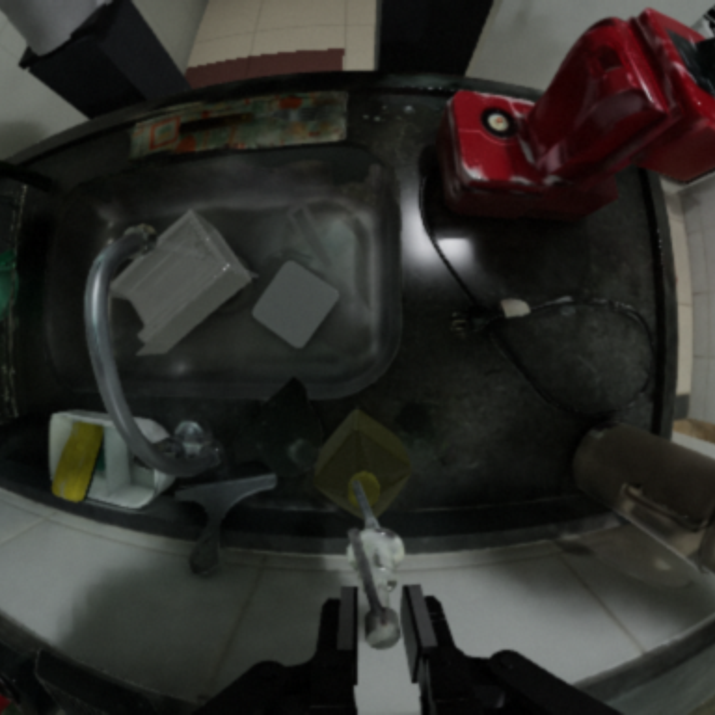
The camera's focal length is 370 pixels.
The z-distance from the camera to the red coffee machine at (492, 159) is 29.5 cm.
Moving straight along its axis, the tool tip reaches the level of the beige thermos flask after 10.8 cm.
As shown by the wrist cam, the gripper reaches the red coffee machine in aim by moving up.
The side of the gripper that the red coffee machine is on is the right.
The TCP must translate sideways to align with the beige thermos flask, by 28.0 cm to the right.
